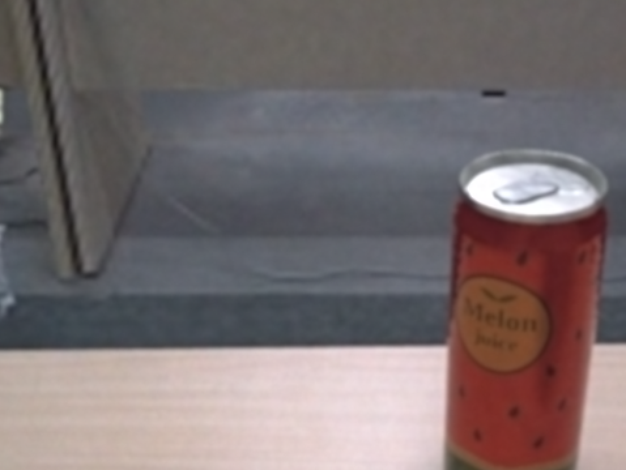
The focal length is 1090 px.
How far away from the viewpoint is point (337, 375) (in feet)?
1.775

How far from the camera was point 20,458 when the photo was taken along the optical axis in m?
0.493

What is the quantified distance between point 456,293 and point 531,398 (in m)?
0.049

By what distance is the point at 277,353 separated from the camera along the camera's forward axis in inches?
22.06

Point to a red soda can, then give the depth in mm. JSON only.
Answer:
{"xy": [523, 222], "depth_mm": 371}

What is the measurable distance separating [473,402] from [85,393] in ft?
0.698

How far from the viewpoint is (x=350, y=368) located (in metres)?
0.546

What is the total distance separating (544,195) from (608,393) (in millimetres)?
172

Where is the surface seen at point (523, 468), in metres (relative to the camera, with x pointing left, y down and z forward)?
(-0.082, 0.091, 0.419)

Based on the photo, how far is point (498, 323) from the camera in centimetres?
39.0

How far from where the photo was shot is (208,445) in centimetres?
49.6

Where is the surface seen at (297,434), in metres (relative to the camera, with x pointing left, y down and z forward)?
(0.007, 0.093, 0.501)

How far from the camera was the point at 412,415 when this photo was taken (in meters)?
0.510

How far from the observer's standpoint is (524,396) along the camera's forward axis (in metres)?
0.402

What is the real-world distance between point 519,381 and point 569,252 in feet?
0.183
